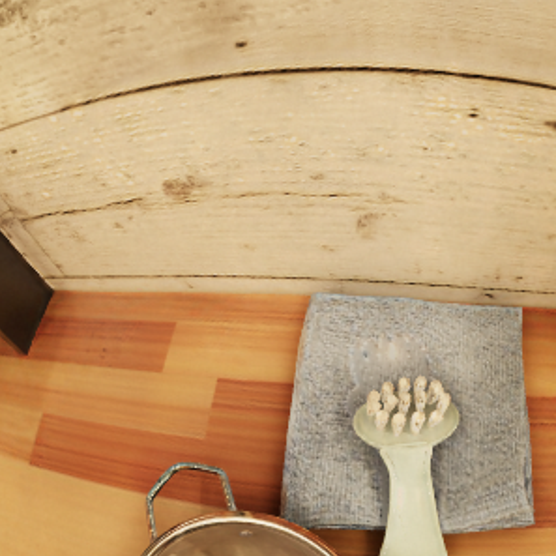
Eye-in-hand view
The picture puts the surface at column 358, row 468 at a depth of 16 cm.
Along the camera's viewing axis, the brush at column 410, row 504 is 14 cm out.
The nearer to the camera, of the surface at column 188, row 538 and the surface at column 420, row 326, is the surface at column 188, row 538.
